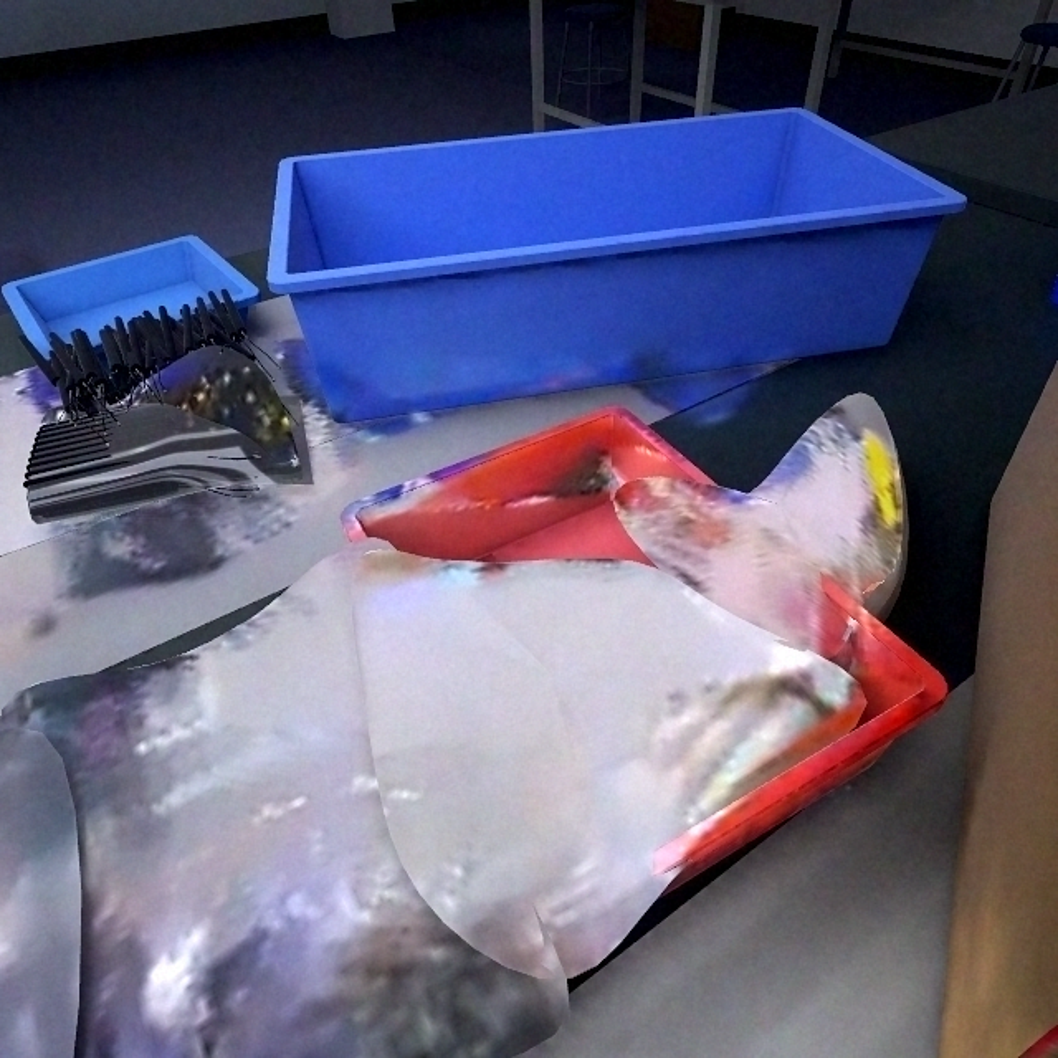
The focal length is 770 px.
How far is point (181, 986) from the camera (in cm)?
29.6
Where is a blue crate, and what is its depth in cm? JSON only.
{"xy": [524, 215], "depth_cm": 90.0}
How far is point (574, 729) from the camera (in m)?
0.362
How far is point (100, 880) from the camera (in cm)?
33.3
